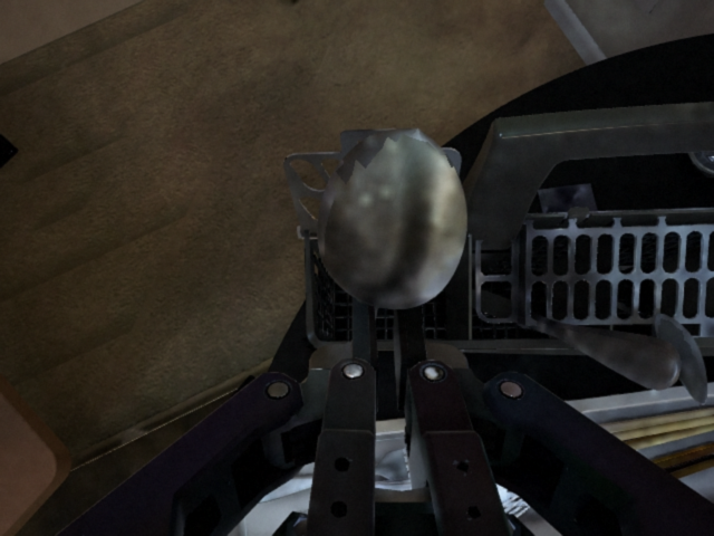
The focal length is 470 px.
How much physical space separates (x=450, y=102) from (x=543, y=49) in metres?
0.30

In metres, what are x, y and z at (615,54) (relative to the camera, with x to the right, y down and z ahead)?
(0.641, -0.530, 1.163)

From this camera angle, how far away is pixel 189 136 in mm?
1301

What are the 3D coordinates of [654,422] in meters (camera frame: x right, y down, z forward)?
(0.235, 0.122, 0.370)

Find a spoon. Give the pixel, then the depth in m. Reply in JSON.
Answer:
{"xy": [385, 218], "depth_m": 0.109}

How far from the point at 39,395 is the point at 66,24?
3.586 ft

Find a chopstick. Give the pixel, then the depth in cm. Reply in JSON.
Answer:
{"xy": [608, 427], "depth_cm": 37.2}

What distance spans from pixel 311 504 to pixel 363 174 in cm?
6.8

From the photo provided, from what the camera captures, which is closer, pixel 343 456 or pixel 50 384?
pixel 343 456

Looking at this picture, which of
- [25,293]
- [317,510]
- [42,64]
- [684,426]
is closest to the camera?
[317,510]

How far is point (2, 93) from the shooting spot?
1.38 metres

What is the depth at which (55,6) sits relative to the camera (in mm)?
1440

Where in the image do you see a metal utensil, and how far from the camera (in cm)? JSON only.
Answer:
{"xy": [636, 352], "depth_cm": 20.0}

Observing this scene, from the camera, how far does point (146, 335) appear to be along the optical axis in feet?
3.86

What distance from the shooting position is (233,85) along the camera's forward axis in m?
1.33

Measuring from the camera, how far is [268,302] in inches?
46.19

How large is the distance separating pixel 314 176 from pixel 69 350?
76.1 cm

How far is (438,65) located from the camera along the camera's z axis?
129.4cm

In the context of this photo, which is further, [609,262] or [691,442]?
[691,442]

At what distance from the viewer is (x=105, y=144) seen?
1.31 meters
